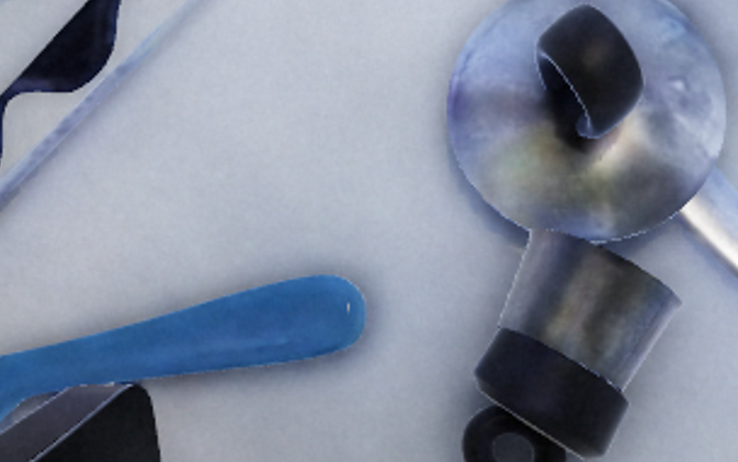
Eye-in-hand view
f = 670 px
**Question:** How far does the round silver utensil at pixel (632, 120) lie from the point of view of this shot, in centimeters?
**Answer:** approximately 17.0 centimeters

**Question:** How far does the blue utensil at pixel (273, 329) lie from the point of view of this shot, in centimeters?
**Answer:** approximately 18.2 centimeters

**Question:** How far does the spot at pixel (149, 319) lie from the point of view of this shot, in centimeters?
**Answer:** approximately 19.0 centimeters

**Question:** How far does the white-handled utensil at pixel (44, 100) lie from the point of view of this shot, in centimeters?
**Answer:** approximately 20.7 centimeters

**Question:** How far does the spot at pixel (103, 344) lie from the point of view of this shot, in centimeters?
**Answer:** approximately 18.9 centimeters

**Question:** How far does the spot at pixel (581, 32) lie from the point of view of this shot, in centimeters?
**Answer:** approximately 14.8 centimeters

